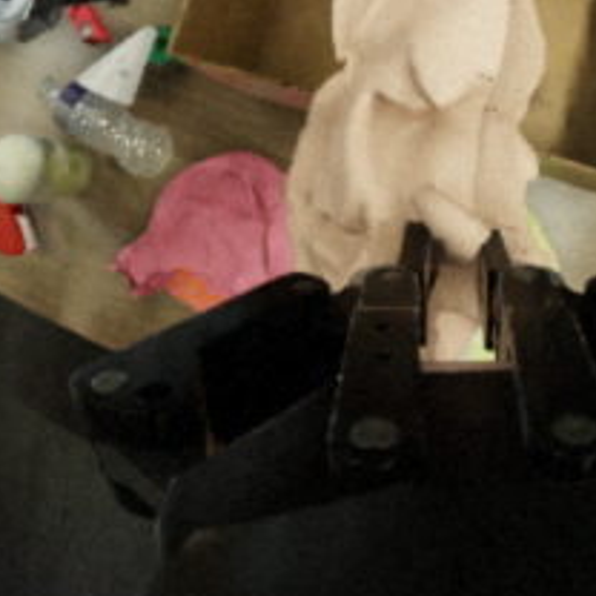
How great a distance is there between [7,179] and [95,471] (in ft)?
4.39

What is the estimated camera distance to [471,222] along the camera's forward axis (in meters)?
0.14

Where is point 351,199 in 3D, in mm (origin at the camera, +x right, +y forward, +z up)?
(17, 177, 32)

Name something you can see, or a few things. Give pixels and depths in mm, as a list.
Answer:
- plastic water bottle [153,156]: 640 mm

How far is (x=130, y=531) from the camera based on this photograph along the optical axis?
5.637 feet

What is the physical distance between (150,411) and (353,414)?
0.102ft

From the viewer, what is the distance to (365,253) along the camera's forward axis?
0.17 m

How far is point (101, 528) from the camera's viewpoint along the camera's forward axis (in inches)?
68.44

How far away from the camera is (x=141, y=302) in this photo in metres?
0.75

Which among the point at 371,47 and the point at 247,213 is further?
the point at 247,213

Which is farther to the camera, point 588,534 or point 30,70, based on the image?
point 30,70

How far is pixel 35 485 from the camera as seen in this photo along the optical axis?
174.6 cm

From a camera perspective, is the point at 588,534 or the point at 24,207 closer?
the point at 588,534

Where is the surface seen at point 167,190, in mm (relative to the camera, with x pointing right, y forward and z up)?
(-165, 685, 127)

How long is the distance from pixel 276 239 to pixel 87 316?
0.31 metres

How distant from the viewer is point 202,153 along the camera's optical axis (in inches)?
27.10

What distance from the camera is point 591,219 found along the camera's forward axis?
2.064ft

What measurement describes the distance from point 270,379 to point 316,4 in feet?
2.00
